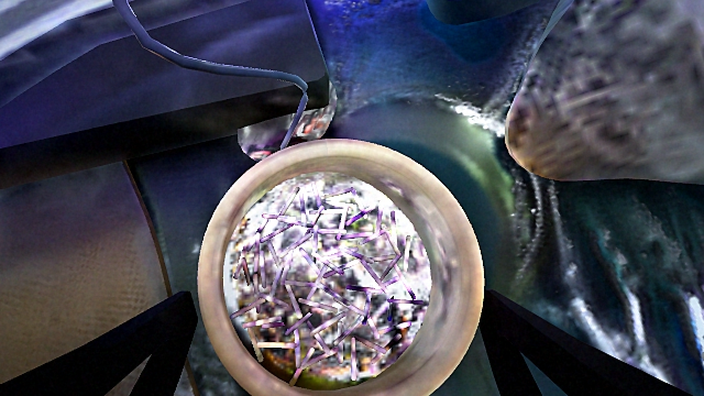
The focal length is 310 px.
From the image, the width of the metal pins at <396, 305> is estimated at 7.3 cm.
